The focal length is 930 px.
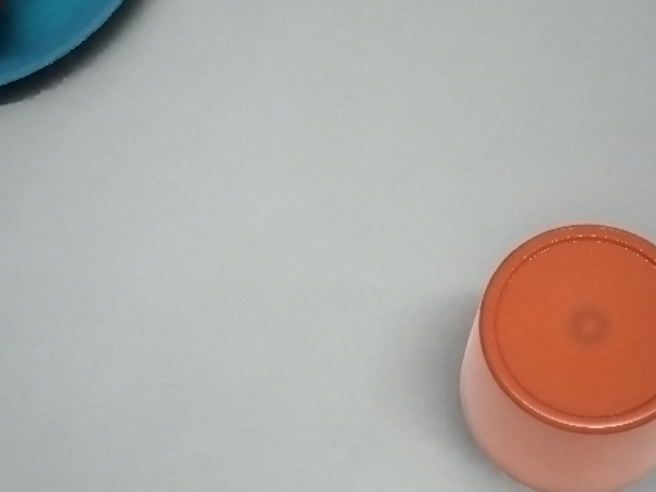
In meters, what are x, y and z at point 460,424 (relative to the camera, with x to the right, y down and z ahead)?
(0.026, 0.035, 0.183)

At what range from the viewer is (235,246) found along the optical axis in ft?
0.667

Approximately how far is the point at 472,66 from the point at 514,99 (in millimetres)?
12

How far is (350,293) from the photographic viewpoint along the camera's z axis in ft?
0.640

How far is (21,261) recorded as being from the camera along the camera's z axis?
212 millimetres

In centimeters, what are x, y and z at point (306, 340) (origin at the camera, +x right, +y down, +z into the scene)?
(-0.4, 2.0, 19.4)

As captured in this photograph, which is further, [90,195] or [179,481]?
[90,195]

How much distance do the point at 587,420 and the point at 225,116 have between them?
0.386 ft

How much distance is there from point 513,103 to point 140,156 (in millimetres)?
85

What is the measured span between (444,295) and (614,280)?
0.200 feet

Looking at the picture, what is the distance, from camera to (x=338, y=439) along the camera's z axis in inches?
7.32

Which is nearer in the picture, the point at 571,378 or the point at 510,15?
the point at 571,378

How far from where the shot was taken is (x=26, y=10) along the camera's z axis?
0.229 metres

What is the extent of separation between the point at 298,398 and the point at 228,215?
44 millimetres

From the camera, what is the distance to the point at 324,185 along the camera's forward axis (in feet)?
0.669

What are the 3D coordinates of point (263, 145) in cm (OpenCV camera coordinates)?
(-1.5, -2.3, 21.0)

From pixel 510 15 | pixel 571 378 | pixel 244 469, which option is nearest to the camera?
pixel 571 378

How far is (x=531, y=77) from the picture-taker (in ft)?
0.664

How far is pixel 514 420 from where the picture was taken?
137mm

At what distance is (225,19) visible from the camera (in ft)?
0.729

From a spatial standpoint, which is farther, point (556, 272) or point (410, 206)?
point (410, 206)

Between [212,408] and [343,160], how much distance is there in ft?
0.199

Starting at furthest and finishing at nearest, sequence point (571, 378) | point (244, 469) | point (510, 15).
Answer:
point (510, 15), point (244, 469), point (571, 378)
